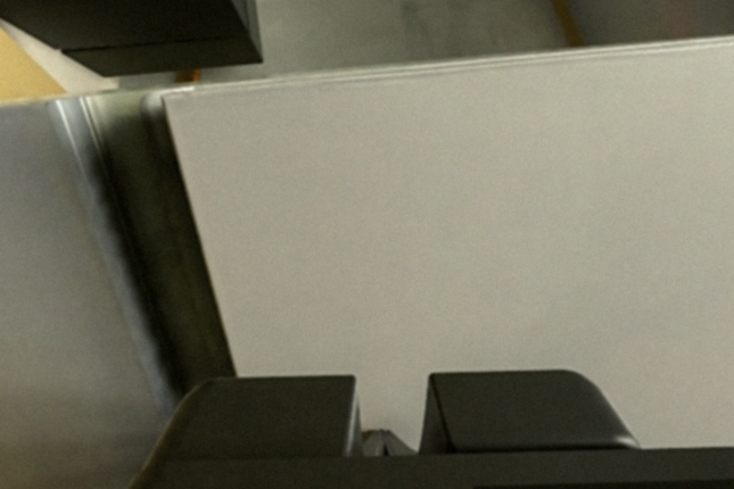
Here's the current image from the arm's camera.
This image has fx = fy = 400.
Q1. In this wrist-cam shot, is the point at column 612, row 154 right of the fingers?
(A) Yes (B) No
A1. A

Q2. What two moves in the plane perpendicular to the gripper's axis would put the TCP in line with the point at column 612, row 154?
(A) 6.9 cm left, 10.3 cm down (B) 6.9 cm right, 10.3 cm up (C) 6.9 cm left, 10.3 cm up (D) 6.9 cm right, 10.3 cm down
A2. B

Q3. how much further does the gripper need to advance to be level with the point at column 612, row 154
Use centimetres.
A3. 1.0 cm

